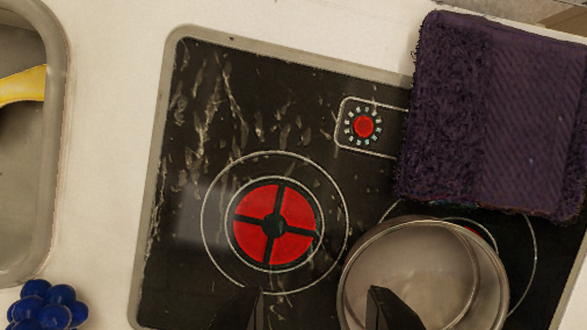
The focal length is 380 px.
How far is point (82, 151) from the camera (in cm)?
23.1
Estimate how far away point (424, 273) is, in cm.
24.1
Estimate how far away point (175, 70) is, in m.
0.218
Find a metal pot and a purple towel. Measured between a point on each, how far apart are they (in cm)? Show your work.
Metal pot: at (434, 251), depth ~ 23.8 cm
Purple towel: at (494, 105), depth ~ 20.9 cm
Gap in the image plane ~ 8.8 cm
Depth gap = 23.8 - 20.9 = 2.9 cm
Distance = sqrt(gap in the image plane**2 + depth gap**2) = sqrt(8.8**2 + 2.9**2) = 9.3 cm
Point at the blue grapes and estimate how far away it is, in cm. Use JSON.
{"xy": [50, 320], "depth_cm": 22.3}
